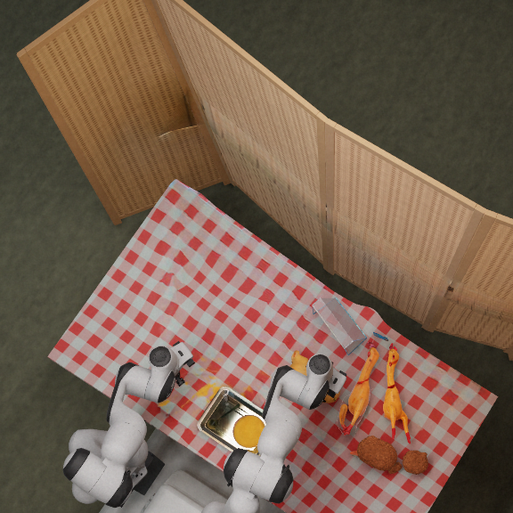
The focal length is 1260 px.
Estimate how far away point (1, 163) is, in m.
5.480
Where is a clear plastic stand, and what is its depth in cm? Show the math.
Position in the image: (335, 311)
Edges: (318, 299), (358, 346)
Size in the image = sqrt((358 - 318)^2 + (346 - 299)^2) = 62 px
Physical size: about 23.2 cm
Distance = focal length * physical size / size in the image = 1260 * 23.2 / 62 = 471.5 cm
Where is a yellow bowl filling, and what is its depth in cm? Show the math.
Position in the image: (244, 421)
Edges: (242, 446), (253, 416)
Size in the image = sqrt((253 - 242)^2 + (446 - 416)^2) = 32 px
Physical size: about 11.0 cm
Distance = focal length * physical size / size in the image = 1260 * 11.0 / 32 = 433.1 cm
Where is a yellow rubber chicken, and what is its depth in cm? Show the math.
Position in the image: (376, 359)
Edges: (342, 433), (385, 336)
Size in the image = sqrt((385 - 342)^2 + (433 - 336)^2) = 106 px
Physical size: about 38.2 cm
Distance = focal length * physical size / size in the image = 1260 * 38.2 / 106 = 454.1 cm
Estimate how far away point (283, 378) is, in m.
4.060
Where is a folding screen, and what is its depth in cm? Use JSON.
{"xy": [368, 209], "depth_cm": 424.5}
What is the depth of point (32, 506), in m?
5.089
